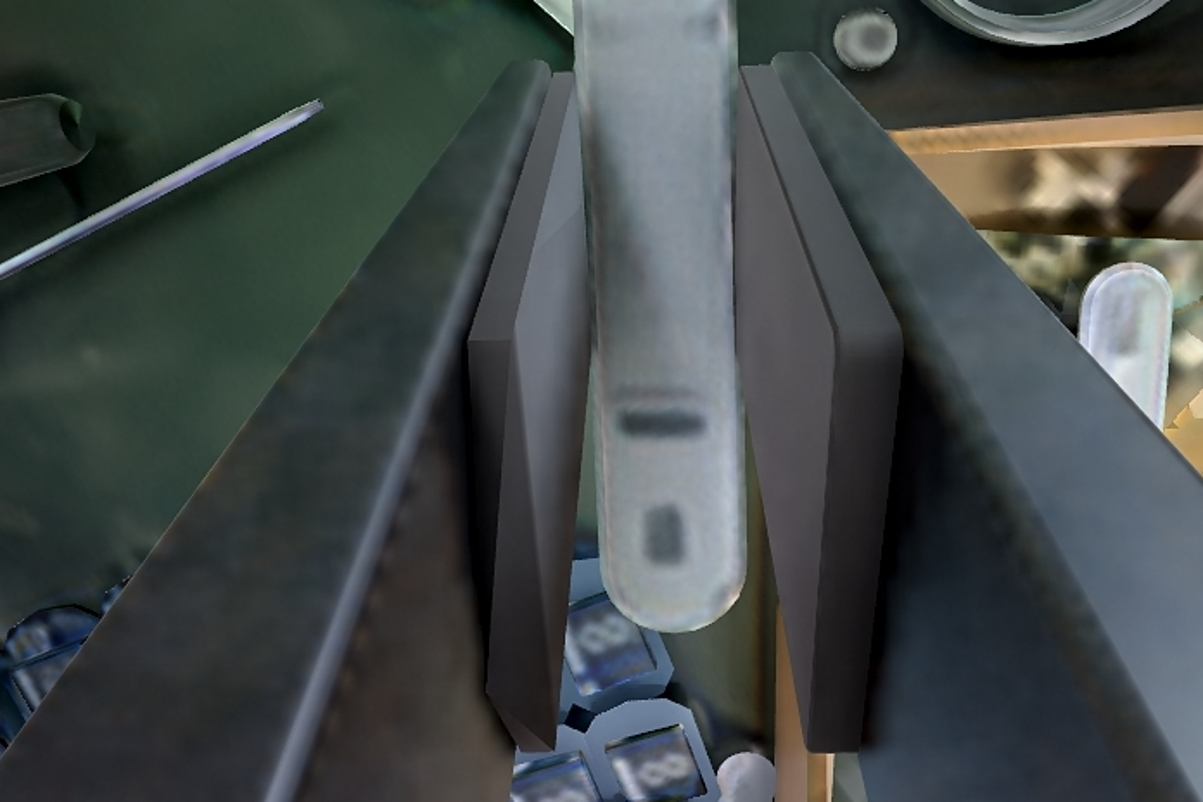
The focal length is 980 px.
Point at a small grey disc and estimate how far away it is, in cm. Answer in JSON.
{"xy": [868, 33], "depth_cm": 17.0}
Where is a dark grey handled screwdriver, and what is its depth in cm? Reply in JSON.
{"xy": [12, 156], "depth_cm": 16.2}
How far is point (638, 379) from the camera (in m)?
0.099
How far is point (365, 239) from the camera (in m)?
0.180
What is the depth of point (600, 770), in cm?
19.4
